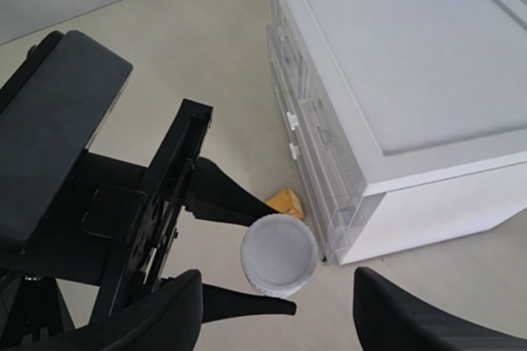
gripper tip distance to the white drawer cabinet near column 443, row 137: 18.5 centimetres.
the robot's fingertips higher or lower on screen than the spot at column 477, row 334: Higher.
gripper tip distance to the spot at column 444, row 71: 25.4 centimetres.
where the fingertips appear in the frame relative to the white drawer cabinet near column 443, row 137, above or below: Below.
